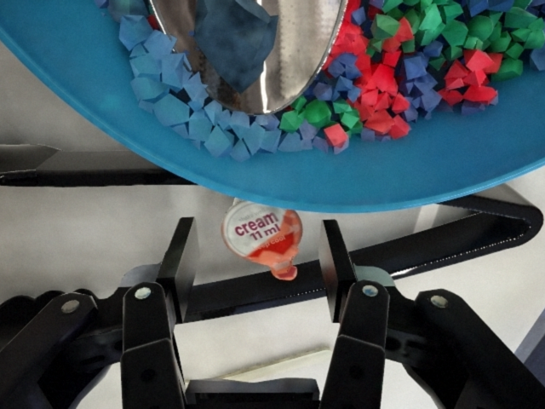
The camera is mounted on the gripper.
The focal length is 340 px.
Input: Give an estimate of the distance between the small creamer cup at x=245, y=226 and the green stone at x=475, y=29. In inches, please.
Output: Approx. 3.9 inches.
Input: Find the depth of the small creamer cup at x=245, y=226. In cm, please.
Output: Approx. 14.2 centimeters.
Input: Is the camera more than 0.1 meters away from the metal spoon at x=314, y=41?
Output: No.
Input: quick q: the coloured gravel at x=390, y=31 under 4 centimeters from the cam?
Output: No.
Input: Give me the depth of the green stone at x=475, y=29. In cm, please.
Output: Approx. 8.7 centimeters.
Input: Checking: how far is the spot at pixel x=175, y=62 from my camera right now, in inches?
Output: Approx. 3.2 inches.
